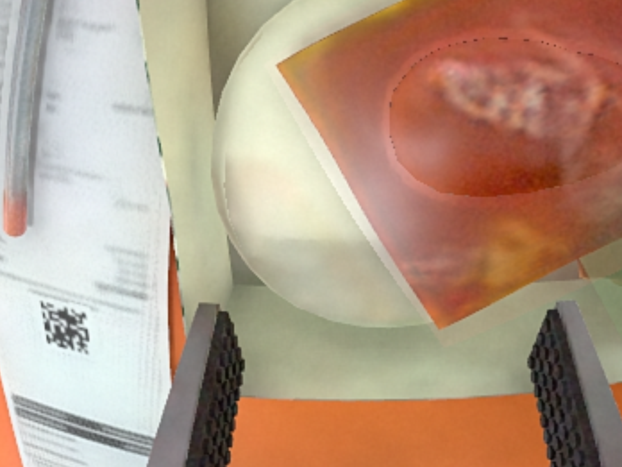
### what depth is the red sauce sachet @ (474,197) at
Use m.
Close to 0.10m.

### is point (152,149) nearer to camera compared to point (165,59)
No

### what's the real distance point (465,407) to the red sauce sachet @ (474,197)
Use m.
It comes to 0.12m.

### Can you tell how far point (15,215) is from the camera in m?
The camera is 0.15m from point (15,215).

